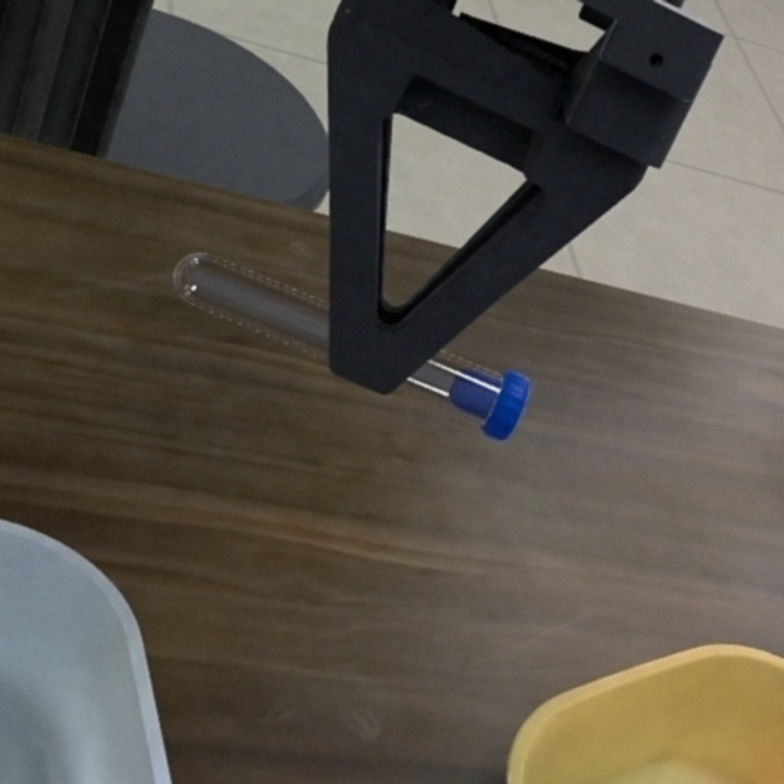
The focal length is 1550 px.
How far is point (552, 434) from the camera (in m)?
0.732
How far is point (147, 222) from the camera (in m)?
0.718
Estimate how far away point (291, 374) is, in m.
0.683
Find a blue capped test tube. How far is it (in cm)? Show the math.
Location: (250, 298)
Opposite edges: (246, 326), (266, 278)
Apparent span = √((266 − 246)² + (326 − 278)²) = 52 px
True span ≈ 1.1 cm
Distance from the camera = focal length × true span / apparent span = 1550 × 1.1 / 52 = 32.8 cm
